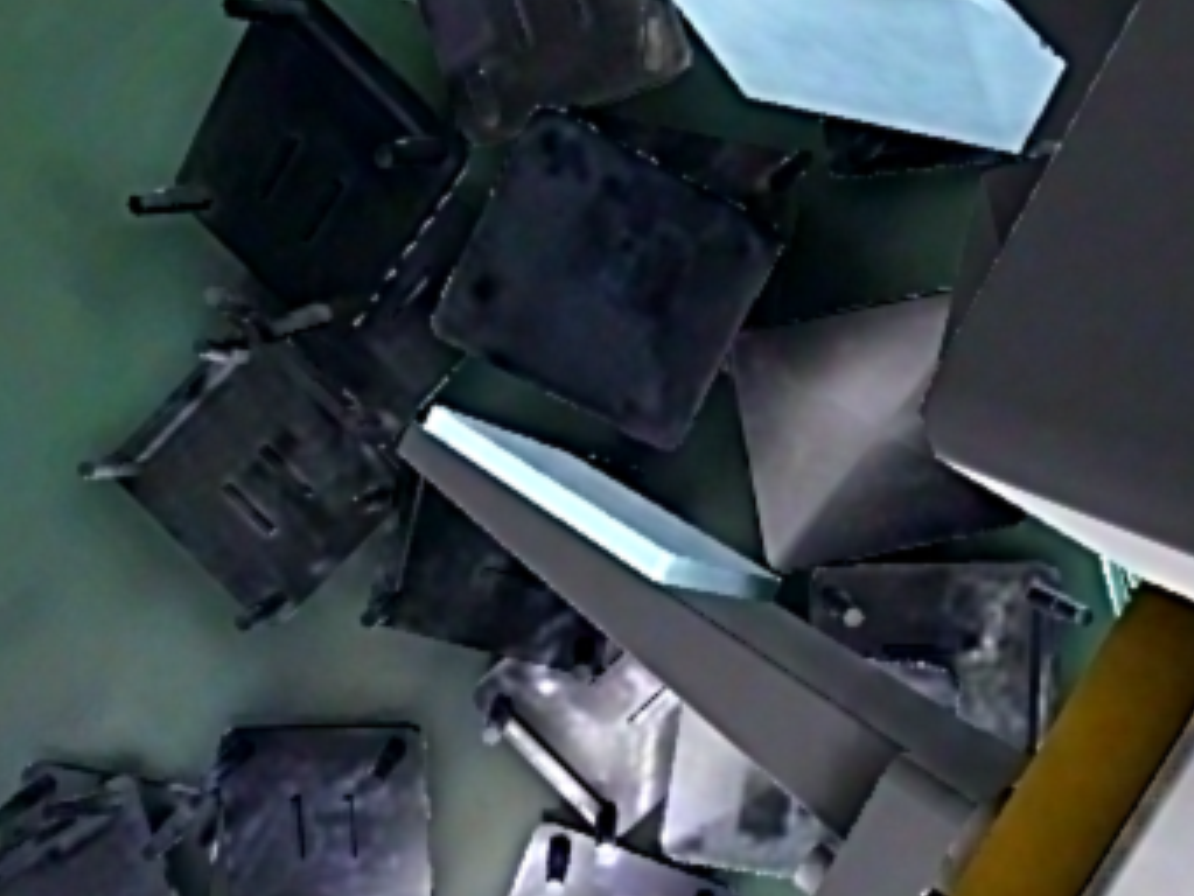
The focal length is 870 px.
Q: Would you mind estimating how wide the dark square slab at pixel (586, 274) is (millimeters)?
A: 44 mm
